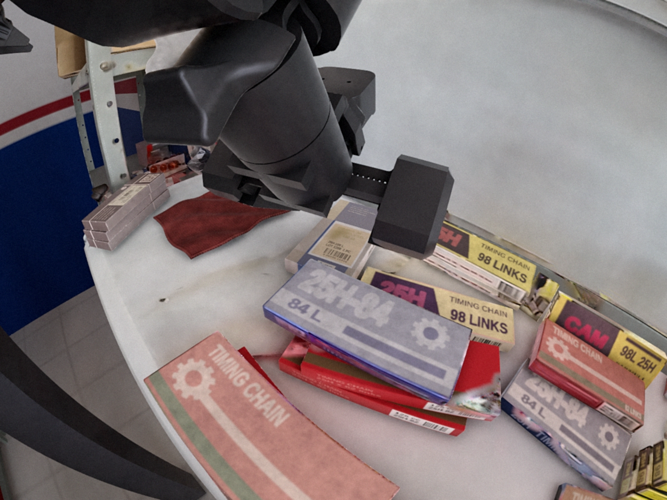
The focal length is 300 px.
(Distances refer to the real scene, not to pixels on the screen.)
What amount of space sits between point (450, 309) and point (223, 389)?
0.613 feet

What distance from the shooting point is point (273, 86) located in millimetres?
93

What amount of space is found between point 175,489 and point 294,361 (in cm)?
136.3

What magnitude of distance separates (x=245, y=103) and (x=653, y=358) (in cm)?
36.3

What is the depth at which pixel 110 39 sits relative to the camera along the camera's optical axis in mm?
60

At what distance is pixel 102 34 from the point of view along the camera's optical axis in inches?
2.21

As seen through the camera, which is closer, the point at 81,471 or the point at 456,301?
the point at 456,301

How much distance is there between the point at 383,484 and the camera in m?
0.104

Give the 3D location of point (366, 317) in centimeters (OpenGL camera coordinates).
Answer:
(2.2, -4.5, -19.4)

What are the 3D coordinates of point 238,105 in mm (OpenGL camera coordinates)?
(-33, 51, -94)

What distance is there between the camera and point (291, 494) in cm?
9.9

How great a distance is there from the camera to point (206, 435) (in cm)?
11.6

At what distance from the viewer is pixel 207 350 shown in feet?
0.507

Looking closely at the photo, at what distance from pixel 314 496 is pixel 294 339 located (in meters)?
0.118

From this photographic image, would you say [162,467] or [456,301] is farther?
[162,467]

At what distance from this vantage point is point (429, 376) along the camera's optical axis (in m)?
0.159

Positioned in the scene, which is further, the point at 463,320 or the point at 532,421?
the point at 463,320
